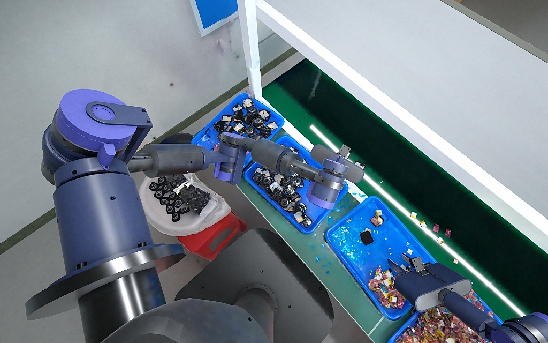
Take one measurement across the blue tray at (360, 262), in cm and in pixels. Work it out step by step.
True span: about 25.4 cm
Edges: (356, 279), (413, 235)
Span in pixels = sqrt((413 - 356)^2 + (279 - 235)^2) = 72 px
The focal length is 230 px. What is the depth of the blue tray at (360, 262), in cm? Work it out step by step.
Distance = focal length * true span / span in pixels = 230 * 25.4 / 72 = 81.1 cm
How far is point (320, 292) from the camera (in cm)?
105.4
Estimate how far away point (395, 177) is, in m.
0.894
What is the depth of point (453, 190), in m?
0.876
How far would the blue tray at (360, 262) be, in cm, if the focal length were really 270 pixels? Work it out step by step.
Distance = focal length * true span / span in pixels = 270 * 25.4 / 72 = 95.2 cm
